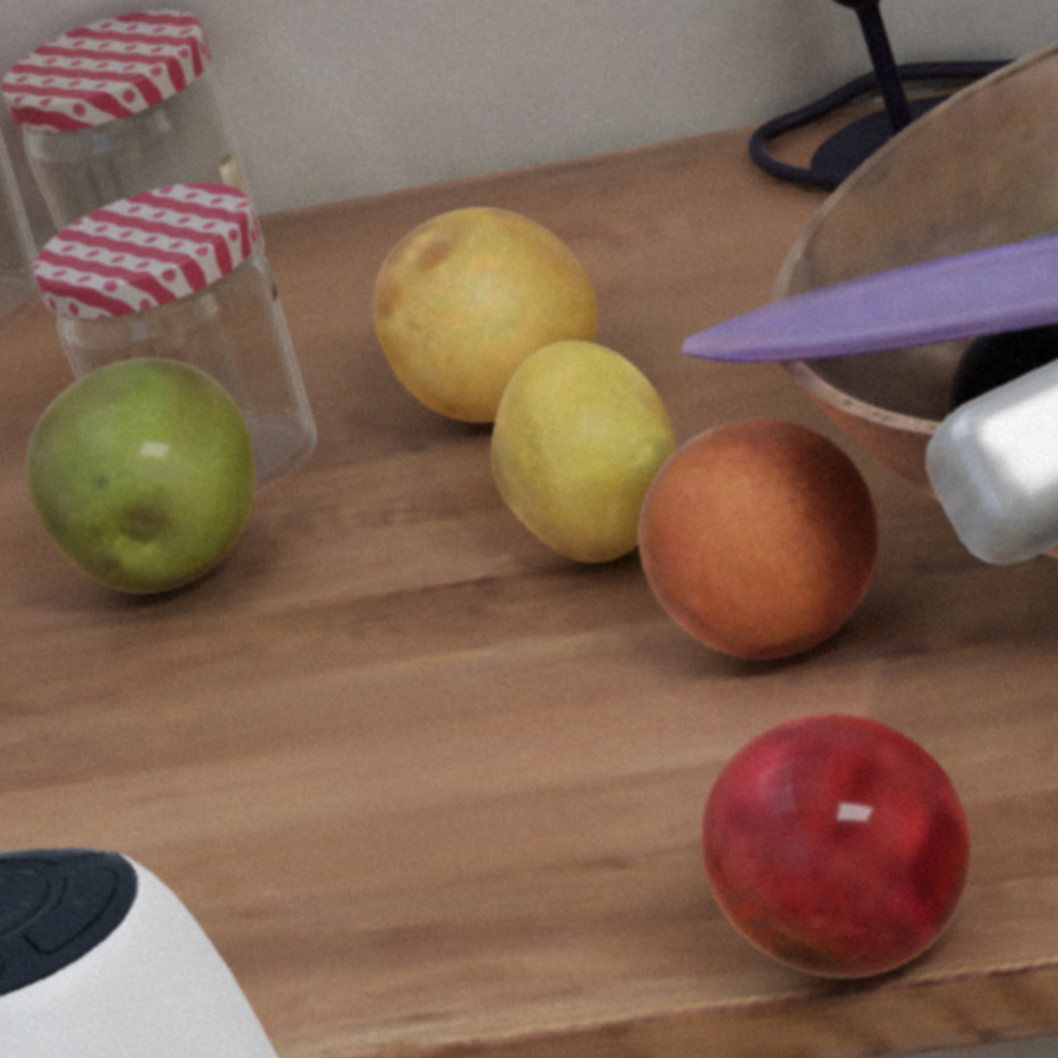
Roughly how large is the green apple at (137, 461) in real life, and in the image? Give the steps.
Real size ≈ 8.1 cm
Edges: (93, 372), (196, 578)
Size in pixels = √((196 - 93)² + (578 - 372)²) = 230 px
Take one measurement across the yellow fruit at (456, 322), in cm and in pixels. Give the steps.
Real size ≈ 7.6 cm
Edges: (394, 371), (560, 241)
Size in pixels = √((560 - 394)² + (371 - 241)²) = 211 px
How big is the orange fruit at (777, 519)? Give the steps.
Real size ≈ 7.8 cm
Edges: (675, 621), (845, 452)
Size in pixels = √((845 - 675)² + (621 - 452)²) = 240 px
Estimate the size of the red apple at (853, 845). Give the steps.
Real size ≈ 7.8 cm
Edges: (701, 845), (969, 845)
Size in pixels = 969 - 701 = 268 px
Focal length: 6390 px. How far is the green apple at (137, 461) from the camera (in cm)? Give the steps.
Depth = focal length · real size / size in pixels = 6390 · 8.1 / 230 = 225.0 cm
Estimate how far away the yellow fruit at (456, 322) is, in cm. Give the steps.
Depth = focal length · real size / size in pixels = 6390 · 7.6 / 211 = 230.2 cm
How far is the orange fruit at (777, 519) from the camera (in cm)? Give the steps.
Depth = focal length · real size / size in pixels = 6390 · 7.8 / 240 = 207.7 cm
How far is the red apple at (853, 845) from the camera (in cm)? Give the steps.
Depth = focal length · real size / size in pixels = 6390 · 7.8 / 268 = 186.0 cm
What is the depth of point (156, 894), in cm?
137.6
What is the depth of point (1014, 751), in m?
1.99
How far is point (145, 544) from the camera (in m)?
2.24
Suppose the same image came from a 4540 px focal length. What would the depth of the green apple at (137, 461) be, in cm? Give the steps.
Depth = focal length · real size / size in pixels = 4540 · 8.1 / 230 = 159.9 cm
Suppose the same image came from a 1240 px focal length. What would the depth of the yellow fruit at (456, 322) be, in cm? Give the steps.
Depth = focal length · real size / size in pixels = 1240 · 7.6 / 211 = 44.7 cm
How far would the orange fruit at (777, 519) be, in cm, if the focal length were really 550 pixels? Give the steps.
Depth = focal length · real size / size in pixels = 550 · 7.8 / 240 = 17.9 cm
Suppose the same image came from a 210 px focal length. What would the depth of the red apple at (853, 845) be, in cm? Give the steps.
Depth = focal length · real size / size in pixels = 210 · 7.8 / 268 = 6.1 cm
